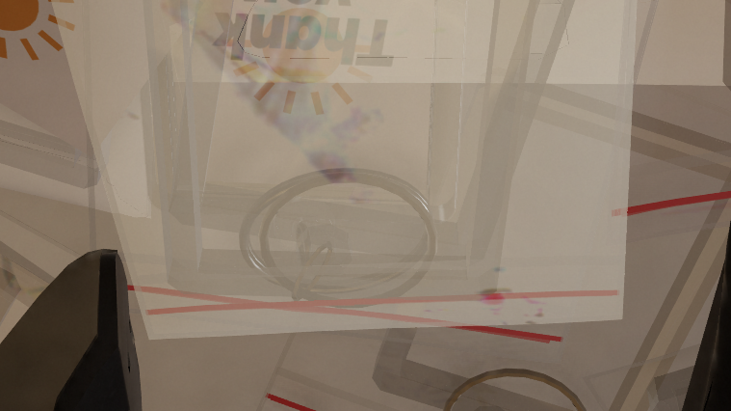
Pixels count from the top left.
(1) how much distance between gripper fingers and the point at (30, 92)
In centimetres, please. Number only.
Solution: 6.7
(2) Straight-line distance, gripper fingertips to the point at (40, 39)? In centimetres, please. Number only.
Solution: 6.4
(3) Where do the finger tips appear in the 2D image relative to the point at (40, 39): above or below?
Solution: below
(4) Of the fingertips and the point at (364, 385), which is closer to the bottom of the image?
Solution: the point at (364, 385)
